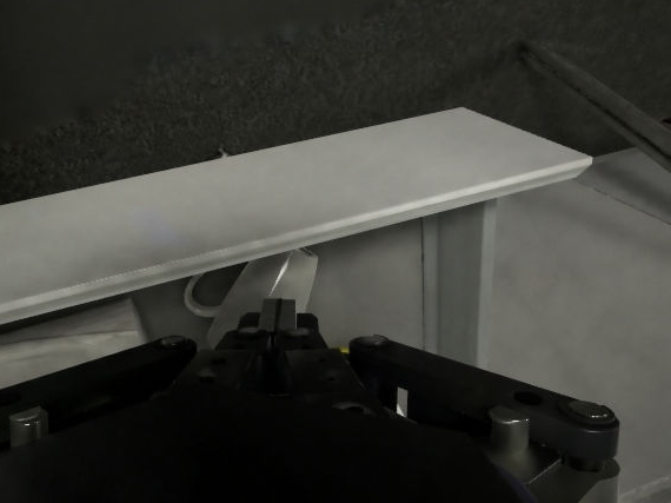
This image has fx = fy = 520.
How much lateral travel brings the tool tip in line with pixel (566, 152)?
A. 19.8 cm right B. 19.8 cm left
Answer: A
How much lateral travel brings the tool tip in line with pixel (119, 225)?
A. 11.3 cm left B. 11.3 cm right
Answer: A
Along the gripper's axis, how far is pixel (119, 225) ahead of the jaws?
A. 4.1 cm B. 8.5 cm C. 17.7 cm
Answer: C
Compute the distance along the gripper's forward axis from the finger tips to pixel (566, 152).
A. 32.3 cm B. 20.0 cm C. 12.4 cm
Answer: B
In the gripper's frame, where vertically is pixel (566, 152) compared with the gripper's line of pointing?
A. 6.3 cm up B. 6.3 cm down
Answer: A
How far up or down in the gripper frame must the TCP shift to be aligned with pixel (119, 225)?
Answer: 1.4 cm up.
